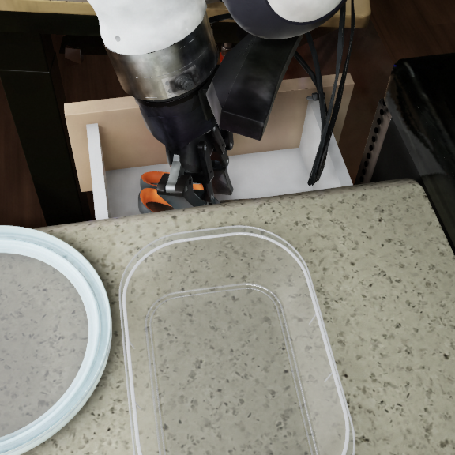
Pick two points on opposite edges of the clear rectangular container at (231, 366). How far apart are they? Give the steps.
Physical span ≈ 13.3 cm
Opposite edges: (124, 355), (327, 337)
Apparent span = √((327 - 124)² + (355 - 337)²) = 204 px
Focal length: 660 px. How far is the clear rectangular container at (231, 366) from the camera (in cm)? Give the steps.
Distance from the camera = focal length × physical span / apparent span = 660 × 13.3 / 204 = 43.0 cm
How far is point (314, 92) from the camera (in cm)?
71.0
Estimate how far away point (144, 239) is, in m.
0.545
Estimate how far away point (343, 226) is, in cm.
55.4
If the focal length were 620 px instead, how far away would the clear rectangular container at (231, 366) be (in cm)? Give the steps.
Distance from the camera = focal length × physical span / apparent span = 620 × 13.3 / 204 = 40.4 cm
